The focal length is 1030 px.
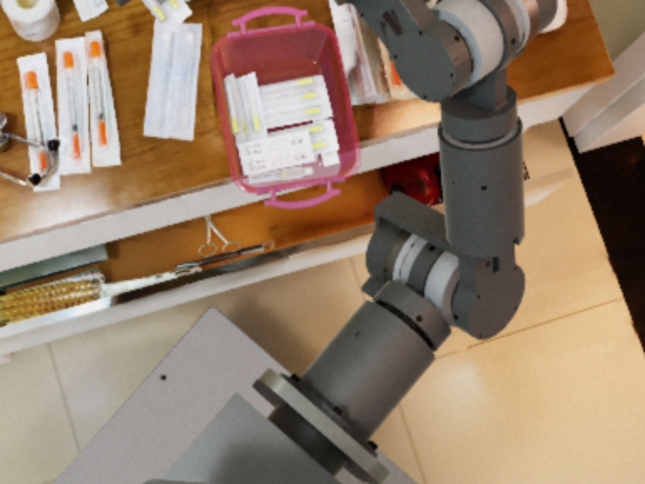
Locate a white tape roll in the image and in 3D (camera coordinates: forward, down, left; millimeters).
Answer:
[24,7], at (1168, -267, 340)

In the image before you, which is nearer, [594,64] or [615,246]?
[594,64]

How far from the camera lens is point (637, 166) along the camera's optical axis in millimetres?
2205

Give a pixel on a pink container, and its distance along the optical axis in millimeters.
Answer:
(319, 57), 1202 millimeters

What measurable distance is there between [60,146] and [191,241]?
1.244 feet

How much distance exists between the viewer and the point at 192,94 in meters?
1.190

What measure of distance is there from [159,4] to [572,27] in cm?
50.1

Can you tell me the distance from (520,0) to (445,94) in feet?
0.327

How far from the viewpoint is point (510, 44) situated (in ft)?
2.726

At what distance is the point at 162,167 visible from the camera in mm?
1172

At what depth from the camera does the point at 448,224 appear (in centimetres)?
96.2

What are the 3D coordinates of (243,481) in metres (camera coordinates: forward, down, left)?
(0.916, 0.216, 0.071)

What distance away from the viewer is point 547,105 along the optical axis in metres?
1.336

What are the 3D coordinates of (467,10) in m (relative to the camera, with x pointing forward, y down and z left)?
(0.816, -0.181, -0.113)

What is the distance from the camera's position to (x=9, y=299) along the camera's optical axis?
1.413 metres

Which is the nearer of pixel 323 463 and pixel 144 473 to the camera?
pixel 323 463

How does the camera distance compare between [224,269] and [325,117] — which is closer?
[325,117]

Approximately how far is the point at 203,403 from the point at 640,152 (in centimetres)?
111.1

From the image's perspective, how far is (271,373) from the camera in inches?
37.87
